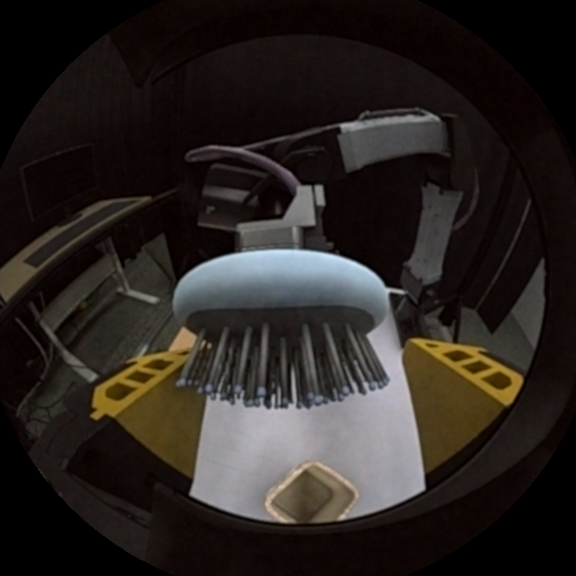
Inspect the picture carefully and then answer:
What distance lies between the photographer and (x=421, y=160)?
0.879 ft

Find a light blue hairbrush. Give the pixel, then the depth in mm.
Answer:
(247, 314), 44 mm

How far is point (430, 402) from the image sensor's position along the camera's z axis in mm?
64

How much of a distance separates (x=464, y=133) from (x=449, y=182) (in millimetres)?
85

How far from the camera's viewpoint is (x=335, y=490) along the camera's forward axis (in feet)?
0.63

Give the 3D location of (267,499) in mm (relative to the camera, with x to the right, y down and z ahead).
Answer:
(-21, 210, 140)

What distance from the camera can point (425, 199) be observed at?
30.0cm

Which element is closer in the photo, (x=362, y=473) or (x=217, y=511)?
(x=217, y=511)

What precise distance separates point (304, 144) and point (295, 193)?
0.08 meters

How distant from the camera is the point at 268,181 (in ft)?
0.60

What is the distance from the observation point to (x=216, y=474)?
22.1 cm

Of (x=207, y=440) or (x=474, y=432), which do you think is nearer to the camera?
(x=474, y=432)

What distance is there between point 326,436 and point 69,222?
1575mm

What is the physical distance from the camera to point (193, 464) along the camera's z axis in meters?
0.07

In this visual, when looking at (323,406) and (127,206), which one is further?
(127,206)

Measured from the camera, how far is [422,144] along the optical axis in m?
0.20

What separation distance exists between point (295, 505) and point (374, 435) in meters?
0.17

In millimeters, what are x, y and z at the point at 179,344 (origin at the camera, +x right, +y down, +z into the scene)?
(-240, 124, 423)
